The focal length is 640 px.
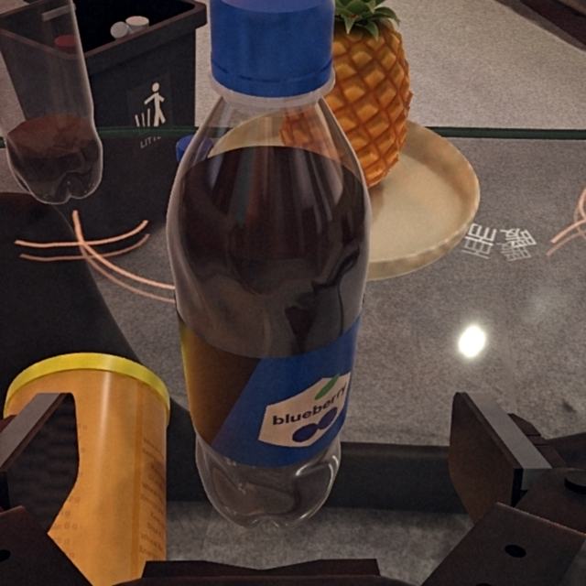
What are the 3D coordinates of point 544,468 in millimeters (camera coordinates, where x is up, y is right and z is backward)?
(-30, 43, -109)

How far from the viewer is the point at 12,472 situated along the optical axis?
0.357 ft

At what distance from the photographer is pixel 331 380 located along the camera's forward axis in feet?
0.709

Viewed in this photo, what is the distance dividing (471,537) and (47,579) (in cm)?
5.1

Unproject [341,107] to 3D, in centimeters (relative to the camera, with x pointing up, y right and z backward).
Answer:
(11.8, 3.1, -40.9)

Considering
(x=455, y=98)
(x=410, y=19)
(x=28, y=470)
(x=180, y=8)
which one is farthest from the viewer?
(x=410, y=19)

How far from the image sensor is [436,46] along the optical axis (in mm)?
1619

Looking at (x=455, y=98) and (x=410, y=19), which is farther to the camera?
(x=410, y=19)

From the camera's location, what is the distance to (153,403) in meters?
0.277

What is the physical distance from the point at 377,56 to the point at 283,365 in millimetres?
269

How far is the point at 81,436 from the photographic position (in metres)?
0.244

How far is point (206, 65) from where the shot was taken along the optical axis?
1.510 metres

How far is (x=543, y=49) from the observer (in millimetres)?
1617

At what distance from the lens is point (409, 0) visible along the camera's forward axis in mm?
1847

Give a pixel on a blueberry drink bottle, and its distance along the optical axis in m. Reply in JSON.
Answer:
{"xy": [247, 243], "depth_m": 0.170}

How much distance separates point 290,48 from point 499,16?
1.859m

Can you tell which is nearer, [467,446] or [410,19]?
[467,446]

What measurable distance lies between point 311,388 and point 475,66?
1.509 m
